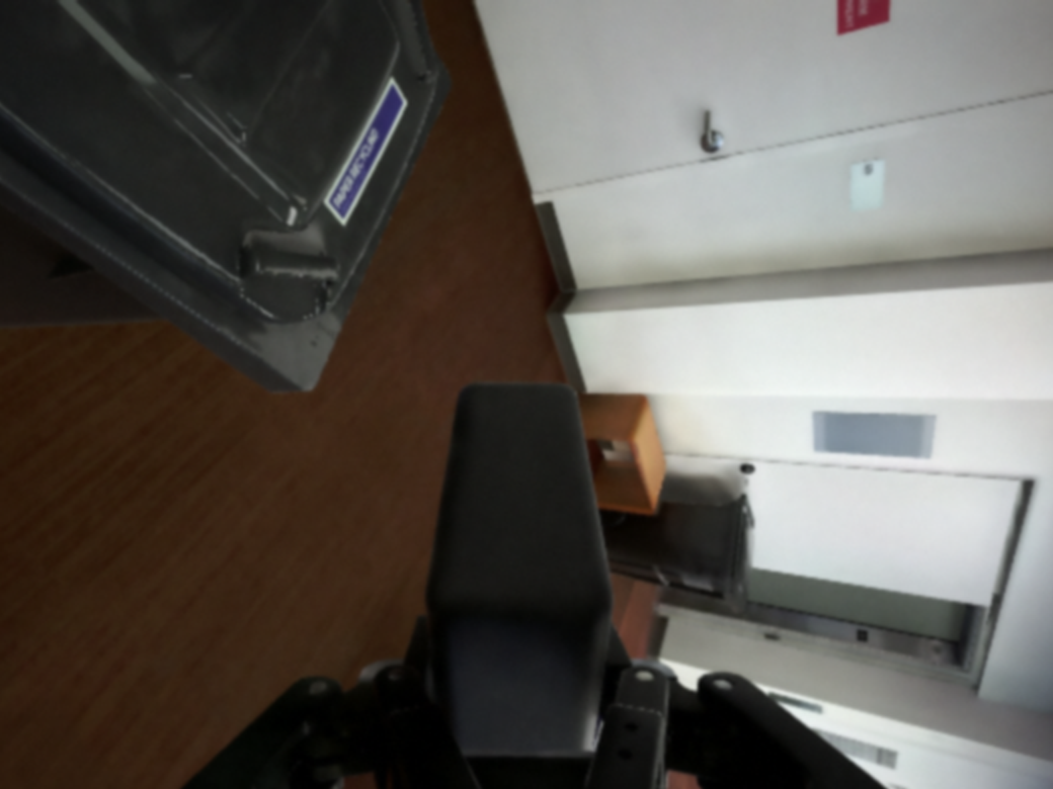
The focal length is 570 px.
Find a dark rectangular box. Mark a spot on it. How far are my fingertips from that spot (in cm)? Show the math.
Where the fingertips would meet: at (512, 640), depth ≈ 19.6 cm
Dark rectangular box: at (500, 542), depth ≈ 15.7 cm
Ahead = object depth - fingertip depth = 15.7 - 19.6 = -3.9 cm
Right of the fingertips ≈ -0.5 cm
Down from the fingertips ≈ -4.3 cm
Distance = sqrt(ahead^2 + right^2 + down^2) = sqrt((-3.9)^2 + (-0.5)^2 + (-4.3)^2) = 5.8 cm
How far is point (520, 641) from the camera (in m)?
0.147
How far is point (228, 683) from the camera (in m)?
1.588
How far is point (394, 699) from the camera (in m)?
0.137
